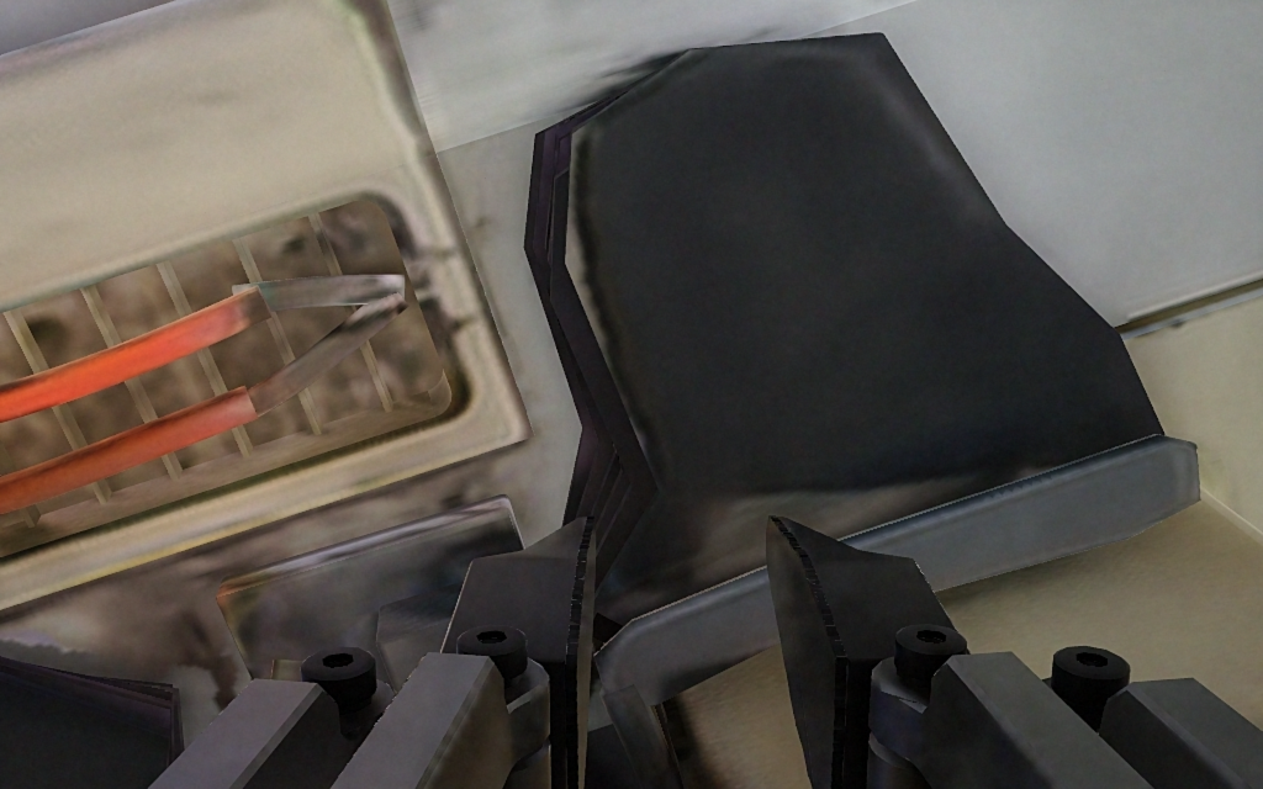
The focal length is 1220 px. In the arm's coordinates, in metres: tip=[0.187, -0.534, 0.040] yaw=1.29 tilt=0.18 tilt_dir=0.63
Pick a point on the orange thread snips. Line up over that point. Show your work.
Orange thread snips: at (310, 292)
Where the gripper would land: (617, 375)
Gap right in the image ~ -0.060 m
Gap up in the image ~ 0.013 m
Image right, in the arm's axes = (cos(yaw), sin(yaw)) = (cos(1.29), sin(1.29)) = (0.277, 0.961)
Image up, in the arm's axes = (-sin(yaw), cos(yaw)) = (-0.961, 0.277)
Move = gap right * image right + gap up * image up = -0.060 * (0.277, 0.961) + 0.013 * (-0.961, 0.277) = (-0.029, -0.054) m
Target = tip + move = (0.187, -0.534) + (-0.029, -0.054) = (0.158, -0.588) m
Distance to move = sqrt((-0.029)**2 + (-0.054)**2) = 0.061 m
Already lined up (within 0.02 m)? 0.061 >= 0.02, so no
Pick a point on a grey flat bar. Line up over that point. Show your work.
Grey flat bar: at (1153, 466)
Where the gripper would land: (617, 375)
Gap right in the image ~ 0.101 m
Gap up in the image ~ -0.016 m
Image right, in the arm's axes = (cos(yaw), sin(yaw)) = (cos(1.29), sin(1.29)) = (0.277, 0.961)
Image up, in the arm's axes = (-sin(yaw), cos(yaw)) = (-0.961, 0.277)
Move = gap right * image right + gap up * image up = 0.101 * (0.277, 0.961) + (-0.016) * (-0.961, 0.277) = (0.043, 0.093) m
Target = tip + move = (0.187, -0.534) + (0.043, 0.093) = (0.230, -0.441) m
Distance to move = sqrt(0.043**2 + 0.093**2) = 0.102 m
Already lined up (within 0.02 m)? 0.102 >= 0.02, so no
